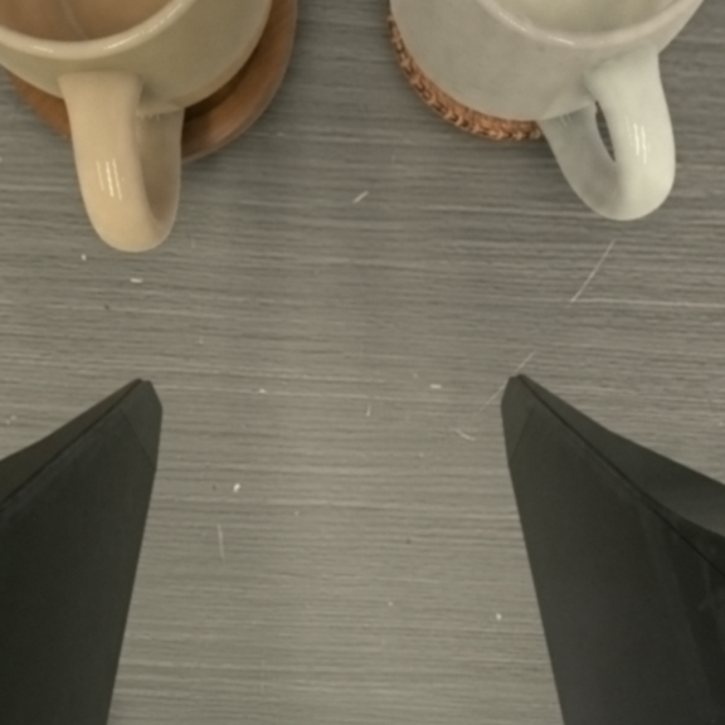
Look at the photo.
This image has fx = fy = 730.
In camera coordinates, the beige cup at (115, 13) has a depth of 259 millimeters.
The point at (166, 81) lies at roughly 208 millimeters from the camera.
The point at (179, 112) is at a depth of 250 millimeters.
